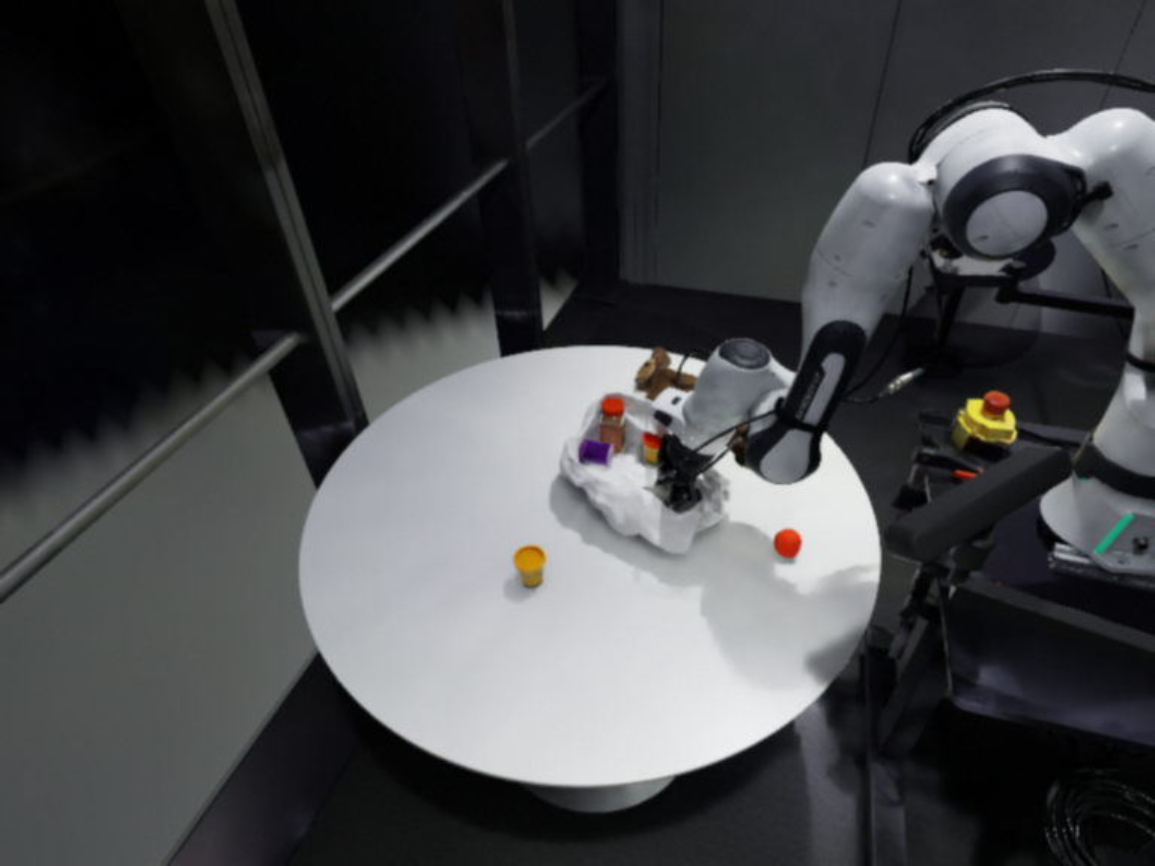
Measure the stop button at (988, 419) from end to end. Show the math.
Real size ≈ 11.2 cm
Edge pixels: (973, 454), (1001, 392)
Size in pixels = √((1001 - 973)² + (454 - 392)²) = 68 px
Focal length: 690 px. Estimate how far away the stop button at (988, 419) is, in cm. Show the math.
Distance = focal length · real size / size in pixels = 690 · 11.2 / 68 = 113.6 cm
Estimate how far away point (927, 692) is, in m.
1.286
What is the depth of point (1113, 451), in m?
0.890
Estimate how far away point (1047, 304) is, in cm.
107.7
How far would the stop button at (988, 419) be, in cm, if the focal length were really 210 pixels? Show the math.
Distance = focal length · real size / size in pixels = 210 · 11.2 / 68 = 34.6 cm
